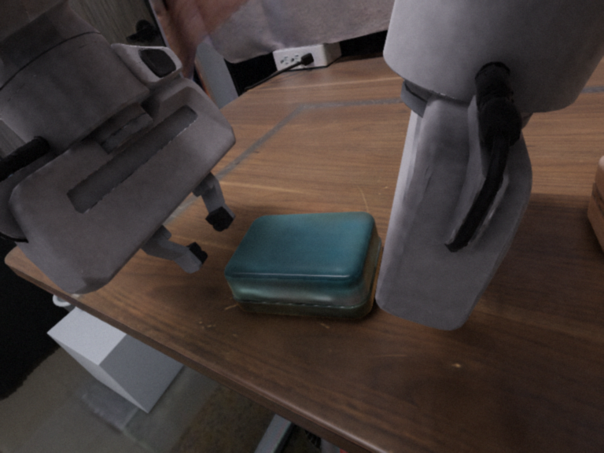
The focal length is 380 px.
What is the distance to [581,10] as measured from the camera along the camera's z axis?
0.398 feet

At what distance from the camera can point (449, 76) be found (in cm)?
14.4

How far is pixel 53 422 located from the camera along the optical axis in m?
1.35

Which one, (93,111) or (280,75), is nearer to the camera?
(93,111)

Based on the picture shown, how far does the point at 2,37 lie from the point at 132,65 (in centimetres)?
8.7

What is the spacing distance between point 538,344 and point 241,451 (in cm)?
109.2

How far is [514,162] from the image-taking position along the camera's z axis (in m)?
0.12

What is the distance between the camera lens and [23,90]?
221 millimetres

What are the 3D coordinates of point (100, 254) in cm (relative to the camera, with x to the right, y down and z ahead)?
(-12.3, 1.7, 22.8)

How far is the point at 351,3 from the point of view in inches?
28.01

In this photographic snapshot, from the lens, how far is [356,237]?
276mm

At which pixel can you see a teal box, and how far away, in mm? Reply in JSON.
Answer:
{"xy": [305, 268], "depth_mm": 264}

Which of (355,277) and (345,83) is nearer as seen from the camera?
(355,277)

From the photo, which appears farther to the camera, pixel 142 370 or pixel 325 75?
pixel 142 370

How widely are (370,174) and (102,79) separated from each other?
0.911 ft

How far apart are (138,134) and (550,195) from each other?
33.7cm

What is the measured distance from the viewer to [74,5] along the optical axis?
1.54 meters

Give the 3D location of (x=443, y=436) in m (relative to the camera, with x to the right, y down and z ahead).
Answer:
(0.075, 0.111, 0.198)
